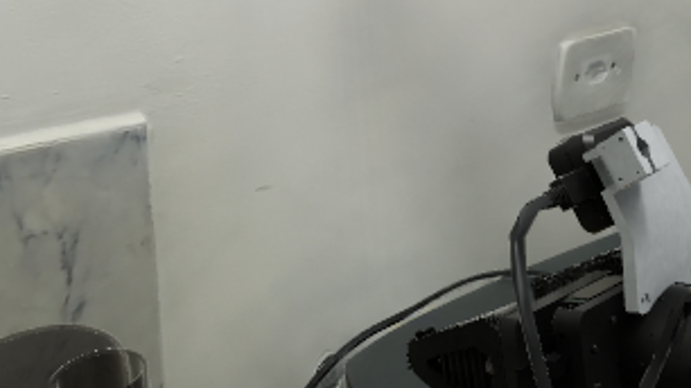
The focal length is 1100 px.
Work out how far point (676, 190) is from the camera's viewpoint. 18.2 inches
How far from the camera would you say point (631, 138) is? 16.4 inches
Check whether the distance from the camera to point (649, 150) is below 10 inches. No
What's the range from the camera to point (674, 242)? 17.9 inches
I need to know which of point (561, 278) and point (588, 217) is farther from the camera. Point (561, 278)
